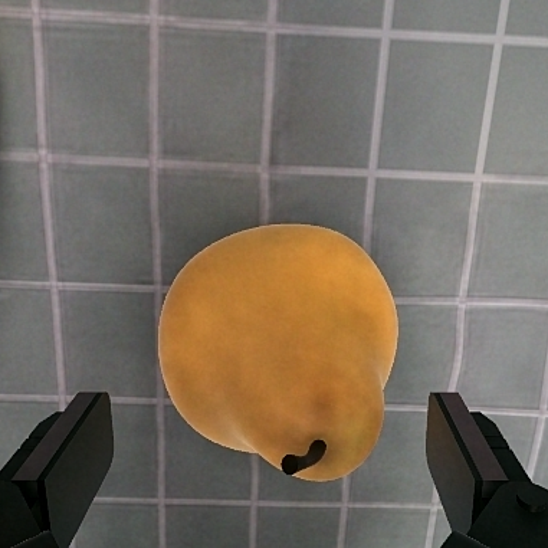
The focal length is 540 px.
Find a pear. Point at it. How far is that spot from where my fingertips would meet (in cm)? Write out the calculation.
Where the fingertips would meet: pixel (270, 411), depth ≈ 15.0 cm
Pear: pixel (258, 354), depth ≈ 13.3 cm
Ahead = object depth - fingertip depth = 13.3 - 15.0 = -1.7 cm
Right of the fingertips ≈ -0.2 cm
Down from the fingertips ≈ -1.9 cm
Straight-line distance = sqrt(ahead^2 + right^2 + down^2) = sqrt((-1.7)^2 + (-0.2)^2 + (-1.9)^2) = 2.6 cm
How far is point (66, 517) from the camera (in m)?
0.116
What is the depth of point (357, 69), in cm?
18.8
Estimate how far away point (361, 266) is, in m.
0.164
